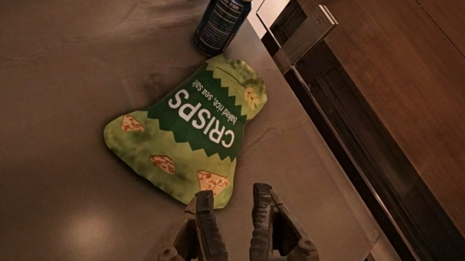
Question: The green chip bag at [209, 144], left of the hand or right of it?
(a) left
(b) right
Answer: a

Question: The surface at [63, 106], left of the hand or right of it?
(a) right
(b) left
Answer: b

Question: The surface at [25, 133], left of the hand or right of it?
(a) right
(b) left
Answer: b

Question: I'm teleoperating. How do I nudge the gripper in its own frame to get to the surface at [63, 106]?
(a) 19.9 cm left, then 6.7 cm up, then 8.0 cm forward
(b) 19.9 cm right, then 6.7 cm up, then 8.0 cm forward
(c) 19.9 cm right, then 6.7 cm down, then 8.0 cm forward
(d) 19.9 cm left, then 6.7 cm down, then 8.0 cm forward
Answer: a

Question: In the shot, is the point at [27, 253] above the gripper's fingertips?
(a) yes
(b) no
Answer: b

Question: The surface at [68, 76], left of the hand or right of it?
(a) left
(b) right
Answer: a

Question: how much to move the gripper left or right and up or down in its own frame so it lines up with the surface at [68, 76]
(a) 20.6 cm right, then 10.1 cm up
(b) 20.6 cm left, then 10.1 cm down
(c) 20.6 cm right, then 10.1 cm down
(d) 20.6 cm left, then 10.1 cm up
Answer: d

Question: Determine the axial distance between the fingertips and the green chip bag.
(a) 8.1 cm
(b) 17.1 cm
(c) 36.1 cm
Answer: a

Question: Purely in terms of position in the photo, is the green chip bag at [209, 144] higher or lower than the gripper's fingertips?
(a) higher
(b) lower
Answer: a

